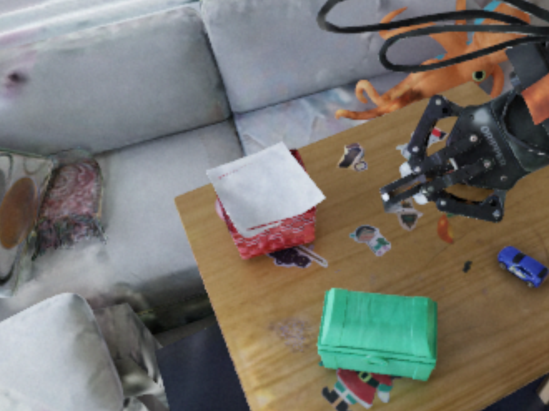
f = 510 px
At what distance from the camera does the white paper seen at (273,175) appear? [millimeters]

759 mm

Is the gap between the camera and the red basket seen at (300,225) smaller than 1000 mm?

yes

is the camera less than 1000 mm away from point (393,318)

yes

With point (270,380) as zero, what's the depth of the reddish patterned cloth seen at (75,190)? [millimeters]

930 mm

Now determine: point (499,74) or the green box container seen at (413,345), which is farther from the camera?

point (499,74)

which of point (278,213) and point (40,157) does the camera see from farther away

point (40,157)

